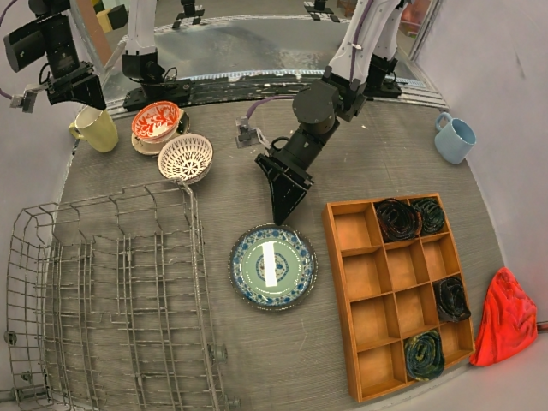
what is distance of the grey dish rack at (210, 355) to the camera
[meters] Roughly is fine. Digits only.
Answer: 0.29
The grey dish rack at (210, 355) is how far from the light blue mug at (458, 139) (meters)? Roughly is fine. Digits only.
Answer: 0.69
What depth would a depth sensor at the camera report for the orange wooden compartment box at (398, 306) (meters)? Roughly is fine. Digits only.
Answer: 0.40
i need the depth for the white patterned bowl at (193, 164)
[meters] Roughly is fine. Digits only.
Answer: 0.50
What's the length of the vector from the white patterned bowl at (193, 164) to the red cloth at (511, 310) (meters)? Roughly is fine. Digits only.
Answer: 0.79
Measure the orange wooden compartment box at (398, 306) to the patterned plate at (266, 257), straight line. [meters] Roughly is fine. Digits only.
Answer: 0.27
